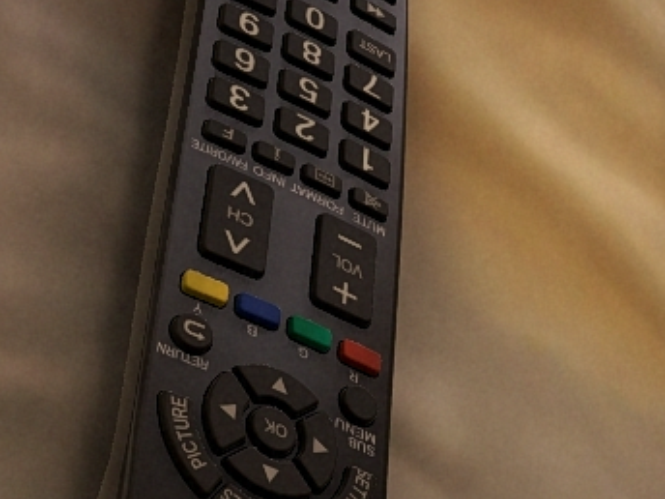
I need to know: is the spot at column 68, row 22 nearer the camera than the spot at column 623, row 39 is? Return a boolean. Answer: True
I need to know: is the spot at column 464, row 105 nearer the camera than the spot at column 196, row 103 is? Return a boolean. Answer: False
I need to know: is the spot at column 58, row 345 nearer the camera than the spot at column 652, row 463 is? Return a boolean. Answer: True
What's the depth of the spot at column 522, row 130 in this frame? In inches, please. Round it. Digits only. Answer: 17
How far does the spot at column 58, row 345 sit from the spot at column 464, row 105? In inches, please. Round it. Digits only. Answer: 5
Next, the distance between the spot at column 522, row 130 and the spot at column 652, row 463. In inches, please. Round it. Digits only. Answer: 4
